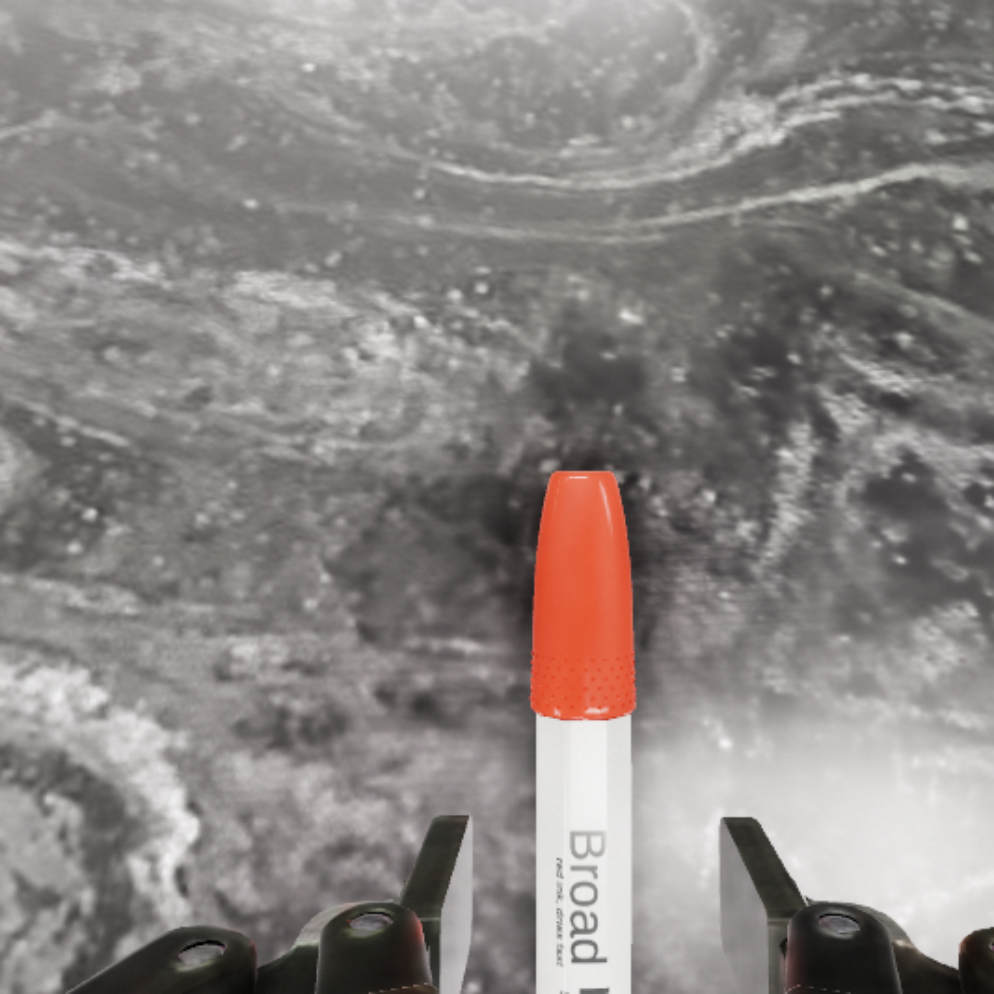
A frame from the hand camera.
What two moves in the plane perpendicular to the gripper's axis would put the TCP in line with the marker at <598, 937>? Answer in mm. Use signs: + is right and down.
1, 24
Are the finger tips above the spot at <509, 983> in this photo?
yes
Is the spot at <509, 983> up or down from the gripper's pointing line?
down
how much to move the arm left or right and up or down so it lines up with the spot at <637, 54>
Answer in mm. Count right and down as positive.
11, -168
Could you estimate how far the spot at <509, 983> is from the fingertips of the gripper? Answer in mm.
59
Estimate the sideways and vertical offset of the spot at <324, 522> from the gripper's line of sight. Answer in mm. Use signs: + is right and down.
-60, -60
